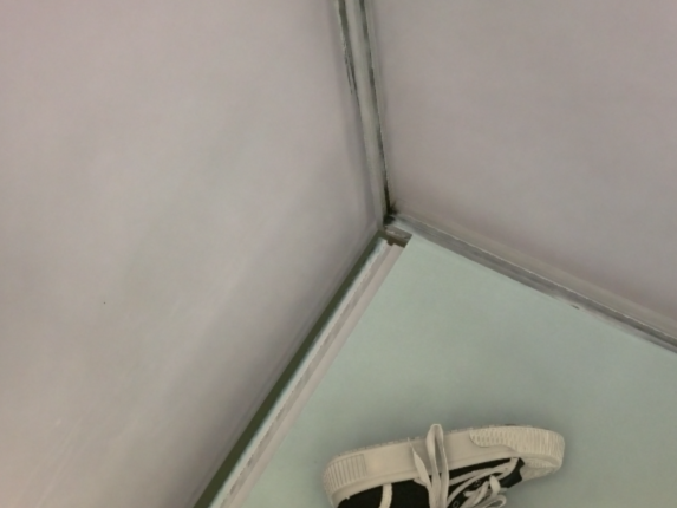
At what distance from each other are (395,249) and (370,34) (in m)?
0.36

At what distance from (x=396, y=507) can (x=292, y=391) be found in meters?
0.24

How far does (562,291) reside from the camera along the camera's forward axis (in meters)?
2.39

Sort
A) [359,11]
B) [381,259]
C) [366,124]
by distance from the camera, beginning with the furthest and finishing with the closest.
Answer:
1. [381,259]
2. [366,124]
3. [359,11]

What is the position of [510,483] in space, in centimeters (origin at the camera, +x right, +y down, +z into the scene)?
(17.9, 23.9, 223.1)

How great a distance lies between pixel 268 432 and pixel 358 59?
43.9cm

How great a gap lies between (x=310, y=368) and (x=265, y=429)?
9.0cm

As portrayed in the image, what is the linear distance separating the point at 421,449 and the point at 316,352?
0.792ft

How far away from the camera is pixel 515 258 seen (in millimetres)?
2403

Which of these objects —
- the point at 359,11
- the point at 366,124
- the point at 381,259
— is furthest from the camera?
the point at 381,259

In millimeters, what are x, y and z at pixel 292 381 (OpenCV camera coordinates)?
(-50, 139, 2349)

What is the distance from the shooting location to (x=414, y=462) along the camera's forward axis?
2163 millimetres

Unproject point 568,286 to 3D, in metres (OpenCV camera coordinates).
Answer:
(0.255, 0.036, 2.379)

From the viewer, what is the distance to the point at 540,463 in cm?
219.4

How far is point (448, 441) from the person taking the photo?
7.118 feet

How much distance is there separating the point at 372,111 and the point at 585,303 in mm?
340

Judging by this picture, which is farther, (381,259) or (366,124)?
(381,259)

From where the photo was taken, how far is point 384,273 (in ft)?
7.89

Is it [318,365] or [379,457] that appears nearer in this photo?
[379,457]

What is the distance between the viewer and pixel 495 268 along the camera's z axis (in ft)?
7.87

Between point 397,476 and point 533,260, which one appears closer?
point 397,476

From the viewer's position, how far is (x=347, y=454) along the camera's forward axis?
2171 mm

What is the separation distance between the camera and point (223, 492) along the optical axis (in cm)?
229.0
